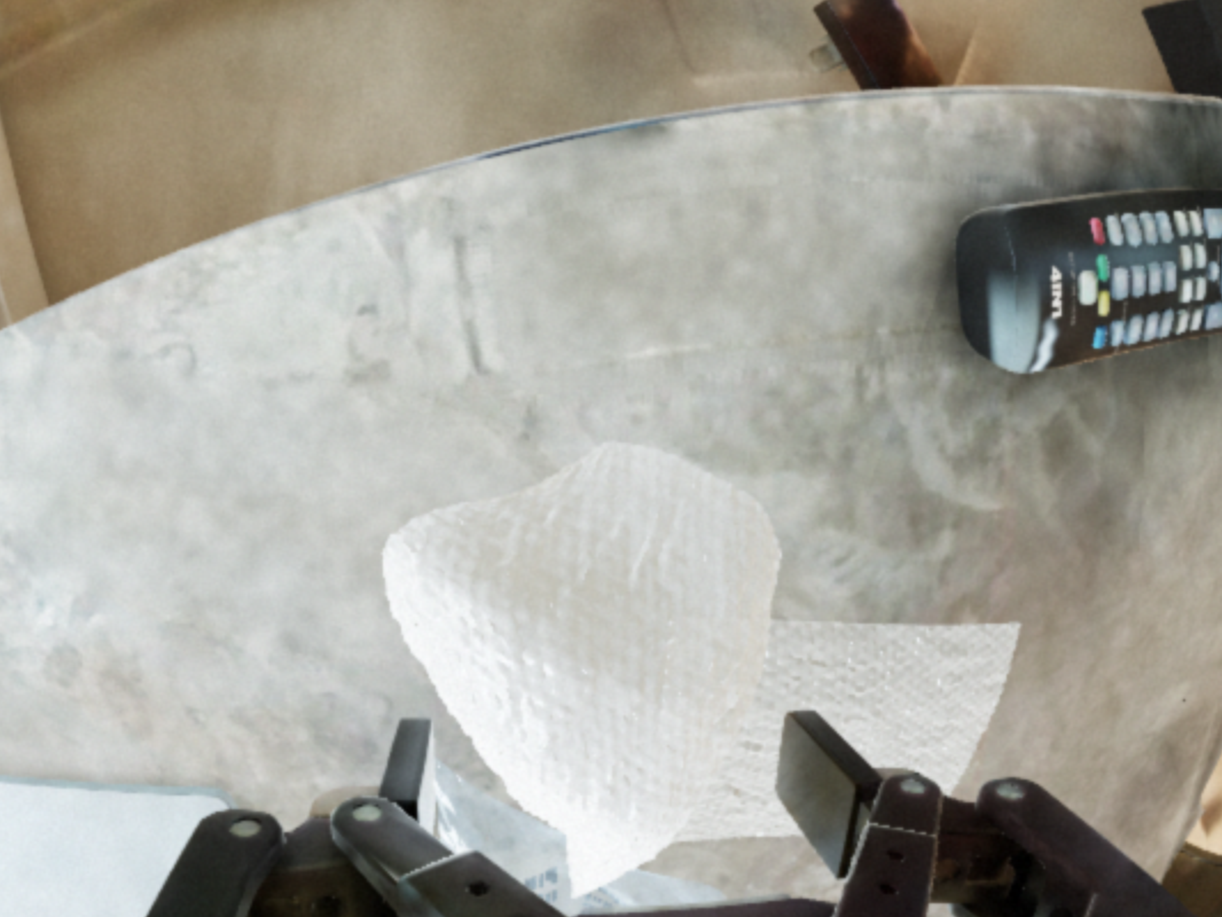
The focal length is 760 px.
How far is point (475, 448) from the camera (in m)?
0.185
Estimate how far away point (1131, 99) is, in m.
0.166
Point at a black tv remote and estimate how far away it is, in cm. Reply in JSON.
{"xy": [1220, 257], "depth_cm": 16.3}
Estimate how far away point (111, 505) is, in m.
0.177
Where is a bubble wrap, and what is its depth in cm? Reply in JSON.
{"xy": [528, 636], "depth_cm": 13.8}
